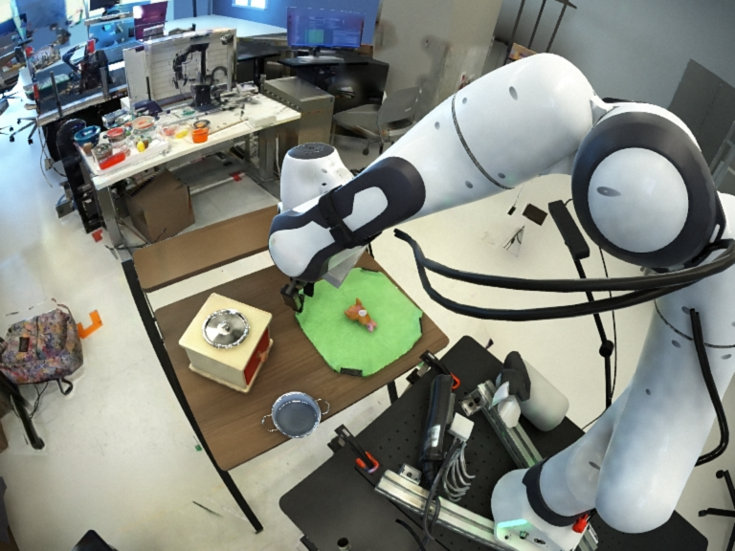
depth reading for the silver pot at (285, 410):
28 inches
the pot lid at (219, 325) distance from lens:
28 inches
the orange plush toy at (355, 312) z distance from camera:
36 inches
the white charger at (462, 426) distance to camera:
27 inches
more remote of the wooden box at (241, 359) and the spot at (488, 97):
the wooden box at (241, 359)
